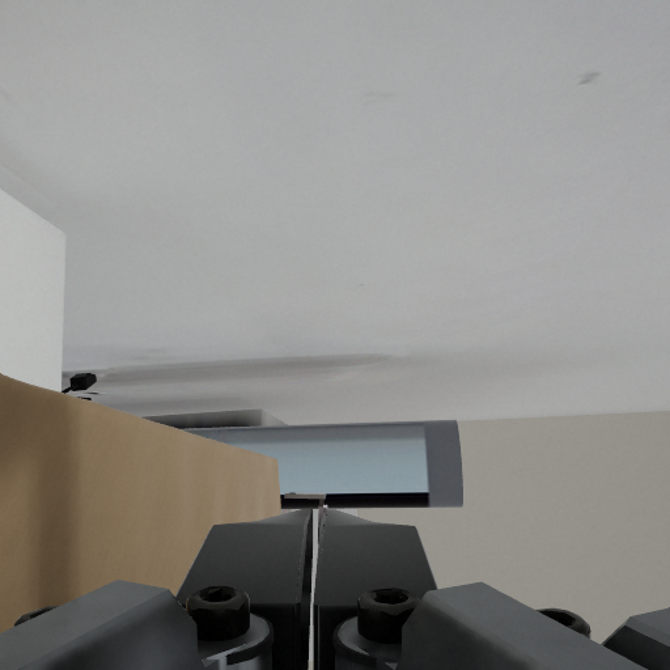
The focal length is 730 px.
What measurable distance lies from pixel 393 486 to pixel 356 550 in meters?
1.107

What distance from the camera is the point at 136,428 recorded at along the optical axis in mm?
172

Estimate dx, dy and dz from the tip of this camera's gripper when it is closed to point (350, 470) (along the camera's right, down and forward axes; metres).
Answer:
(0.027, 0.182, 1.045)

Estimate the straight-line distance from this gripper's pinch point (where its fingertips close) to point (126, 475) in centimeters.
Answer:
5.3

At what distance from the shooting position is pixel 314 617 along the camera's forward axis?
70 mm

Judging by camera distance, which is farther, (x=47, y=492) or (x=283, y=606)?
(x=47, y=492)

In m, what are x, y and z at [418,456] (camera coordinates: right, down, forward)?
(0.131, 0.191, 1.160)

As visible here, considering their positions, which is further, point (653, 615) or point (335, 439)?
point (335, 439)

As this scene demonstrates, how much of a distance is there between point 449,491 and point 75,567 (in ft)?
3.491

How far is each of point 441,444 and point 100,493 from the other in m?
1.045

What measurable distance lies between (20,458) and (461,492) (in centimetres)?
108.6

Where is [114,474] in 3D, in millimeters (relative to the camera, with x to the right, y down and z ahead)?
(-47, 30, 156)

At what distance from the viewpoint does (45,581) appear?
123 millimetres

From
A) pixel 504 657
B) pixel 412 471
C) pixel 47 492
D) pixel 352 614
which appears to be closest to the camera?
pixel 504 657

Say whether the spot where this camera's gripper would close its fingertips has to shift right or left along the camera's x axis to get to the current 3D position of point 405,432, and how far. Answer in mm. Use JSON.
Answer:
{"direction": "right", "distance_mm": 116}

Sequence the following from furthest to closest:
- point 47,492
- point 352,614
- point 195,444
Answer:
point 195,444 → point 47,492 → point 352,614

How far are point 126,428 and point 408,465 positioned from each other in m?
1.024

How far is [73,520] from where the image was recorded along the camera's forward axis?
135 mm

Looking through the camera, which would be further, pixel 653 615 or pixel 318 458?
pixel 318 458

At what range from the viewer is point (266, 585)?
0.245 ft

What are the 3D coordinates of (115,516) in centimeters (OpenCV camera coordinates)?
(-4.6, 3.8, 15.5)

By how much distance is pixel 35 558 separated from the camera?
121 mm

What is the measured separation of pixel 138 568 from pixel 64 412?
4.9 cm

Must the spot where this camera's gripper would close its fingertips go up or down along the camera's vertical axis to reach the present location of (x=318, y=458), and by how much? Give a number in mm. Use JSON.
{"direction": "down", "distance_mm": 165}

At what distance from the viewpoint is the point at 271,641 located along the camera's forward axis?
61 mm

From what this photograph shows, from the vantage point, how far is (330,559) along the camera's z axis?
83 mm

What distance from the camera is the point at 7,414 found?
0.384 ft
